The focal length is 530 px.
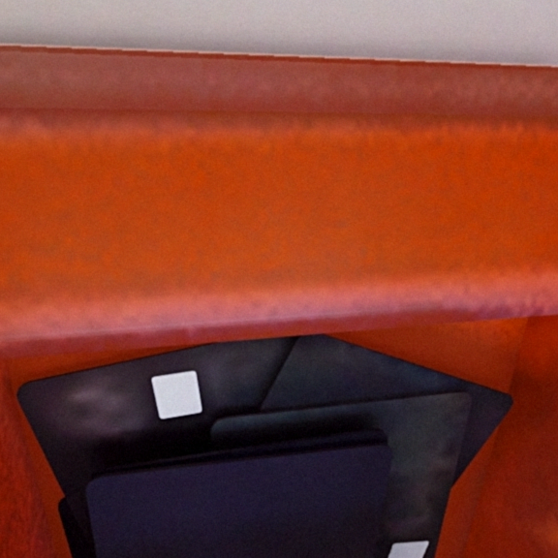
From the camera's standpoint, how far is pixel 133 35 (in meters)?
0.08

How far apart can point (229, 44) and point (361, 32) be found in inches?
0.82

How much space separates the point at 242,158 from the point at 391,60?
0.068 ft

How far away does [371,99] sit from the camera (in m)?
0.06

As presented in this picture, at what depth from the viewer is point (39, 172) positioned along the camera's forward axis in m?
0.06

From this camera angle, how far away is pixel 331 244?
6.2 cm

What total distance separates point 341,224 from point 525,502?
9.1cm

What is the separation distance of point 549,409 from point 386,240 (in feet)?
0.22

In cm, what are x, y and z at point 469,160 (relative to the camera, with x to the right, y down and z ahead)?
(2.4, -1.5, 6.5)

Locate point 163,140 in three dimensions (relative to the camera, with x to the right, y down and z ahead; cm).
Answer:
(-1.2, -1.5, 5.9)

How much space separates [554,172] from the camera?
0.220 feet

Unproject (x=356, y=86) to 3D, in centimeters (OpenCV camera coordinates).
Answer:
(0.9, -2.2, 6.1)

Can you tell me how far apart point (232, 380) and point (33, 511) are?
4.6 centimetres

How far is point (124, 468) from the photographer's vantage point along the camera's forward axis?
0.09 m

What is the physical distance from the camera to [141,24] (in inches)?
3.07

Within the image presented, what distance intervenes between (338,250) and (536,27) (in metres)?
0.06

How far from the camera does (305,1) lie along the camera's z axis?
0.262ft

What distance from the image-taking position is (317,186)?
0.203ft
